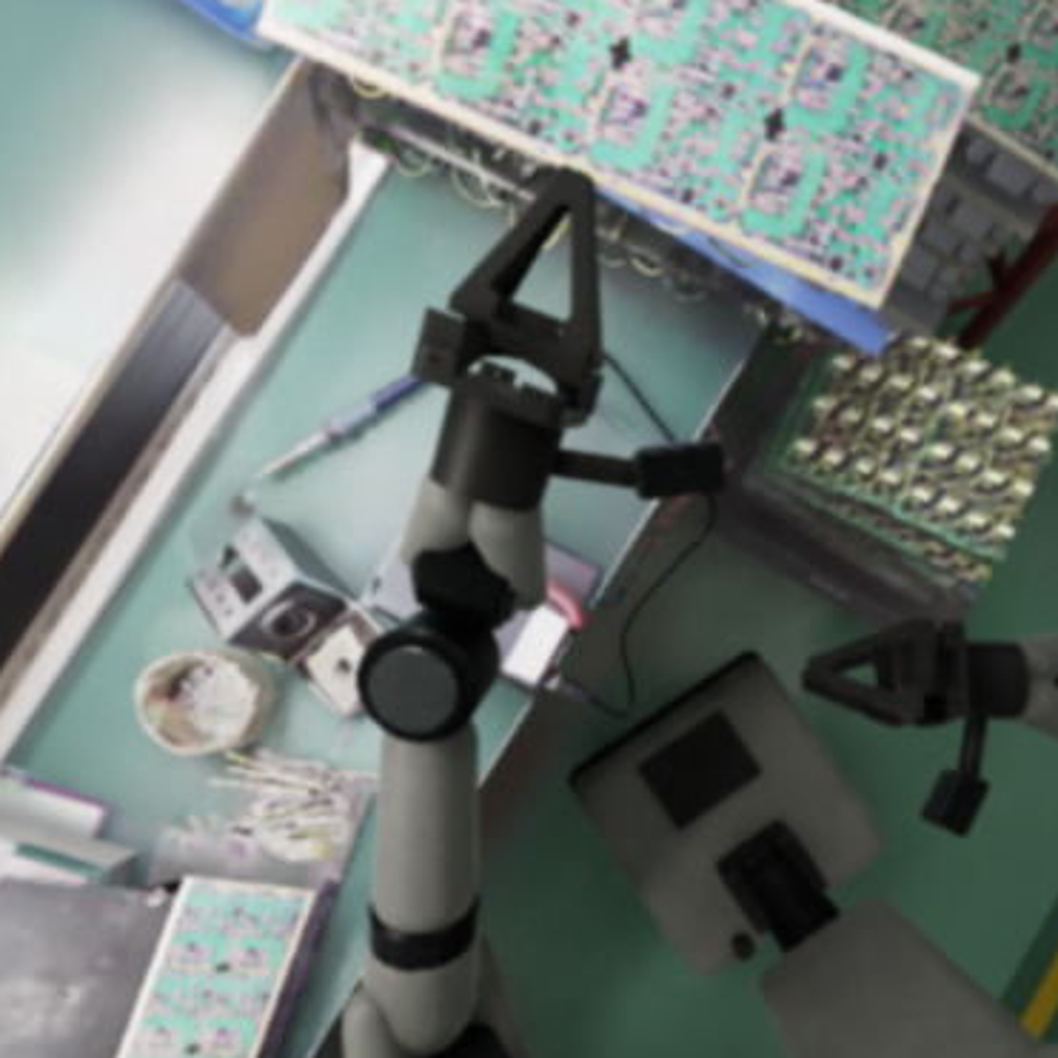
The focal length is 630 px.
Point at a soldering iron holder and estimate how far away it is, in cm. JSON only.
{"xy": [286, 580], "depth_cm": 54.2}
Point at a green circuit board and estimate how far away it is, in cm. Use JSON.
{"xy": [851, 126], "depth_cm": 27.2}
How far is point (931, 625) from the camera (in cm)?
43.0
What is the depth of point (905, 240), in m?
0.278
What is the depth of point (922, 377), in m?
1.009
